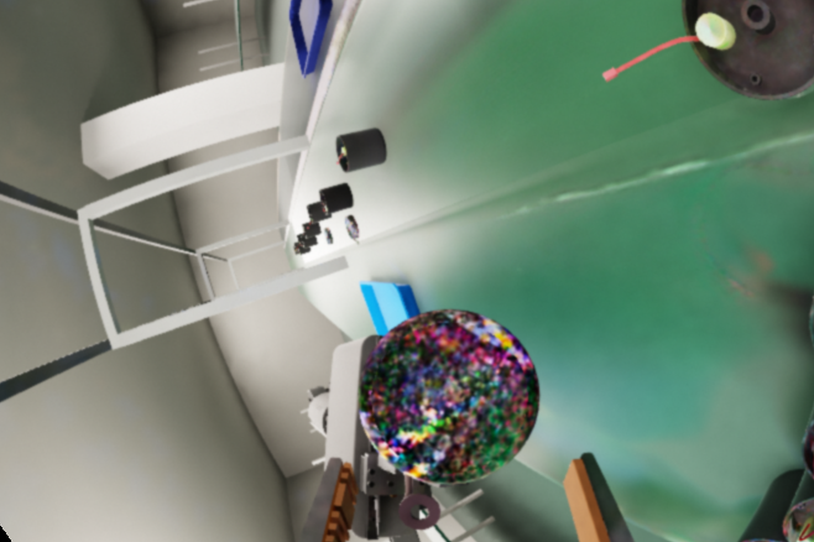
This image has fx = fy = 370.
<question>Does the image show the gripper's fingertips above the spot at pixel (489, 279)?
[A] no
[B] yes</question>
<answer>[A] no</answer>
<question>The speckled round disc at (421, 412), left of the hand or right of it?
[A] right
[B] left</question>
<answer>[B] left</answer>
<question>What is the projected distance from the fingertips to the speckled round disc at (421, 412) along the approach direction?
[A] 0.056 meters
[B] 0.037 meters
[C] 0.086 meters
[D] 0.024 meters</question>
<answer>[B] 0.037 meters</answer>
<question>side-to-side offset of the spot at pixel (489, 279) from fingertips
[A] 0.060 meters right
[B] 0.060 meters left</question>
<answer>[A] 0.060 meters right</answer>
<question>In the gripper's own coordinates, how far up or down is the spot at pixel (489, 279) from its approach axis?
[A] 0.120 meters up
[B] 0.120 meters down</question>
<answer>[B] 0.120 meters down</answer>
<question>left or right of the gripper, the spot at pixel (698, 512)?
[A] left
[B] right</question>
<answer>[B] right</answer>
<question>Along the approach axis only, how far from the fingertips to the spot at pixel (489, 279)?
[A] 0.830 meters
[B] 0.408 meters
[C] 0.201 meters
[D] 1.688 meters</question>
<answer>[B] 0.408 meters</answer>
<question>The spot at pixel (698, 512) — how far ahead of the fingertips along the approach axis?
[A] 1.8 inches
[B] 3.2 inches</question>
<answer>[B] 3.2 inches</answer>
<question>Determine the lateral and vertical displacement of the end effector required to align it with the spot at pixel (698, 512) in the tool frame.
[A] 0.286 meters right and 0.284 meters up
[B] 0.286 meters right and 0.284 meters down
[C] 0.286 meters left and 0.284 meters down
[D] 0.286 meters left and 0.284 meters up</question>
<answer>[B] 0.286 meters right and 0.284 meters down</answer>
